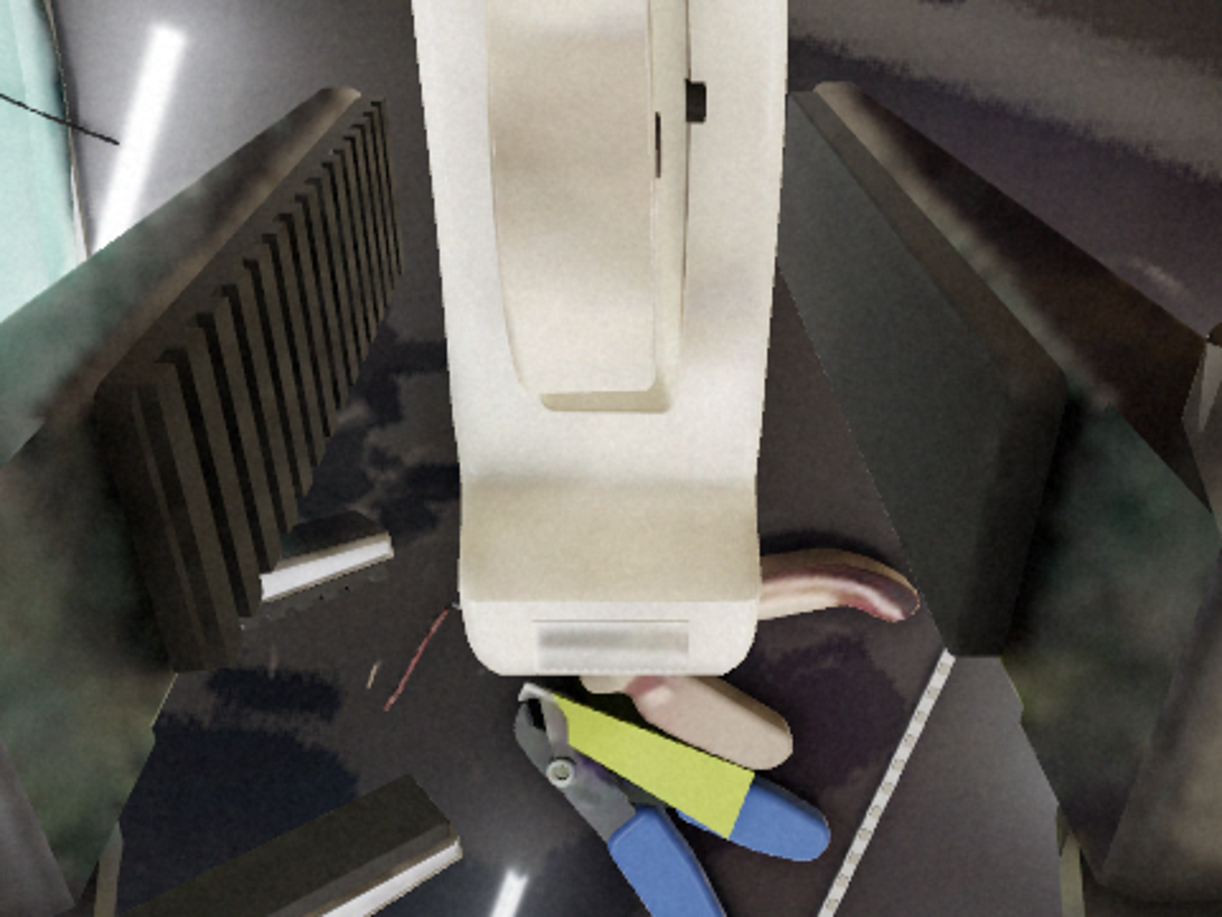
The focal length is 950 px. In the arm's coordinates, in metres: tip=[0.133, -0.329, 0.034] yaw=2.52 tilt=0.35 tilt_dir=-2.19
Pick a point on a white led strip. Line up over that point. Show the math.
White led strip: at (928, 692)
Going straight down, the gripper lands at: (590, 181)
Gap right in the picture ≈ 0.098 m
Gap up in the picture ≈ -0.150 m
Picture right, in the arm's axes = (cos(yaw), sin(yaw)) = (cos(2.52), sin(2.52)) = (-0.813, 0.582)
Picture up, in the arm's axes = (-sin(yaw), cos(yaw)) = (-0.582, -0.813)
Move = gap right * picture right + gap up * picture up = 0.098 * (-0.813, 0.582) + (-0.150) * (-0.582, -0.813) = (0.008, 0.179) m
Goal = tip + move = (0.133, -0.329) + (0.008, 0.179) = (0.141, -0.150) m
Distance to move = sqrt(0.008^2 + 0.179^2) = 0.179 m
Lined up to begin with (within 0.02 m)? 0.179 >= 0.02, so no
